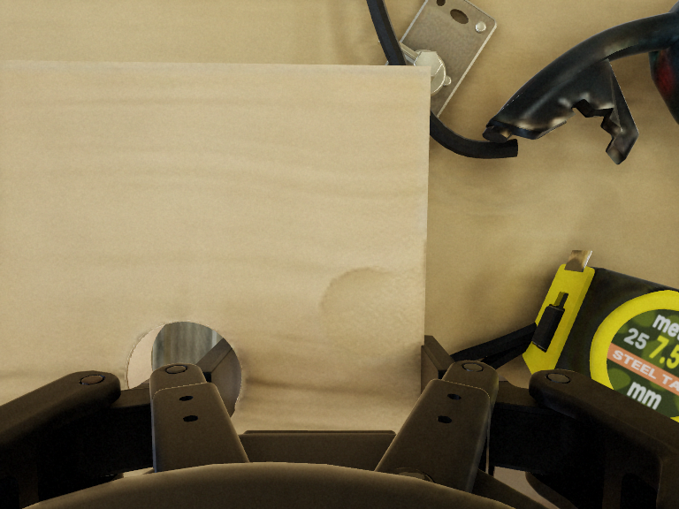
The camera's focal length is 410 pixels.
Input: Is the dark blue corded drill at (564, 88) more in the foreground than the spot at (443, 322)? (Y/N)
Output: Y
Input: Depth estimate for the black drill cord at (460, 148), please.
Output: Approx. 0.170 m
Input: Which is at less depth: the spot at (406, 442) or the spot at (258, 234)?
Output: The spot at (406, 442)
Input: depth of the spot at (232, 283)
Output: Approx. 0.132 m
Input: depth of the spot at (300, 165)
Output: Approx. 0.130 m
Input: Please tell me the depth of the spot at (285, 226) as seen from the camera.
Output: Approx. 0.131 m
